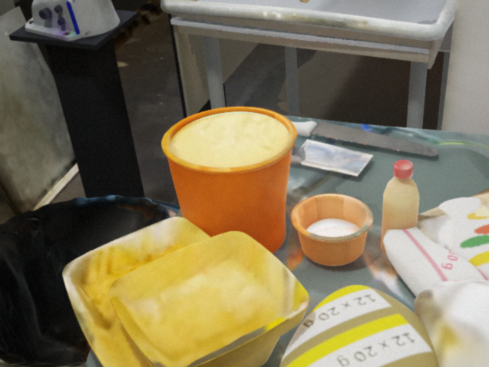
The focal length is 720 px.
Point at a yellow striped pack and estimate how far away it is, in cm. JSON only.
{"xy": [365, 363], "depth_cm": 85.8}
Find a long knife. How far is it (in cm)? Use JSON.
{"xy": [355, 133], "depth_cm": 140.1}
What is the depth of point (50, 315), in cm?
154.7
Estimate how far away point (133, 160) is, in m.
1.990
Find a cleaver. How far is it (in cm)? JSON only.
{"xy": [345, 160], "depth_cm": 133.0}
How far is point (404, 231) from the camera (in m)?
1.087
